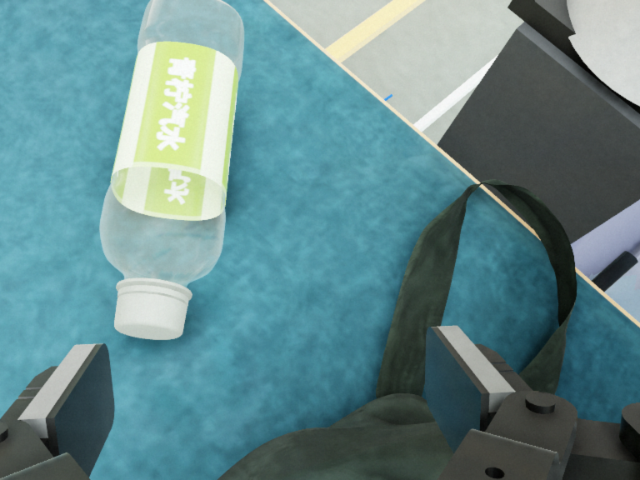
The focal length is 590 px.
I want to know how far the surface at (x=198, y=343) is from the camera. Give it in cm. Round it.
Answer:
28 cm
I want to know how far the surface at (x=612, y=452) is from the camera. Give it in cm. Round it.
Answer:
10 cm
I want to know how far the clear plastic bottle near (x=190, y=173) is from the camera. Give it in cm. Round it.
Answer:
26 cm
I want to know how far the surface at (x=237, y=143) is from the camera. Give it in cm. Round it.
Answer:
33 cm
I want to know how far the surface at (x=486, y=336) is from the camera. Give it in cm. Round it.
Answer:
31 cm
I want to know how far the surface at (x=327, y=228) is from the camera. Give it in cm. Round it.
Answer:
32 cm
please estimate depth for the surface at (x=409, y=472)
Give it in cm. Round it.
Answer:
22 cm
